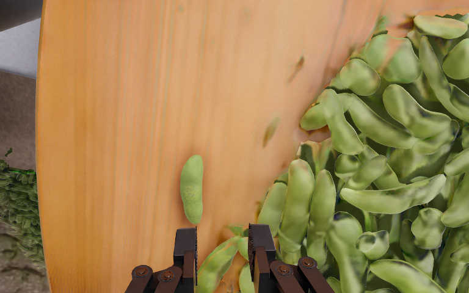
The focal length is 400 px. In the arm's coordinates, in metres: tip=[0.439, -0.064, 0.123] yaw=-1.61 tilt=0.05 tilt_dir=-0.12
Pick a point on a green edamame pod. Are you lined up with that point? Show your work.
Green edamame pod: pixel (186, 181)
Going straight down, the gripper lands at: (218, 185)
Gap right in the image ≈ -0.017 m
Gap up in the image ≈ 0.009 m
Image right, in the arm's axes = (cos(yaw), sin(yaw)) = (cos(-1.61), sin(-1.61)) = (-0.039, -0.999)
Image up, in the arm's axes = (-sin(yaw), cos(yaw)) = (0.999, -0.039)
Move = gap right × image right + gap up × image up = -0.017 × (-0.039, -0.999) + 0.009 × (0.999, -0.039) = (0.010, 0.017) m
Goal = tip + move = (0.439, -0.064) + (0.010, 0.017) = (0.449, -0.047) m
Distance to move = √(0.010² + 0.017²) = 0.01972 m
Lined up (within 0.02 m)? 0.01972 < 0.02, so yes
